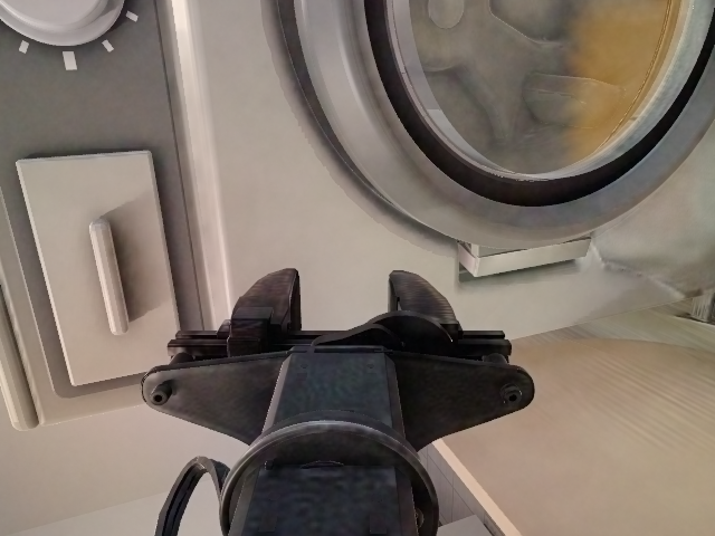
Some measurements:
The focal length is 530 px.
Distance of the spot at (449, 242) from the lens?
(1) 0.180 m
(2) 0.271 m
2
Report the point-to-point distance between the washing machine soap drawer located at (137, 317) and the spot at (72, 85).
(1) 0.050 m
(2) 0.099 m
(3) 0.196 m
2
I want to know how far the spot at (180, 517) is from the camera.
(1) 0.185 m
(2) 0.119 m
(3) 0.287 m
2
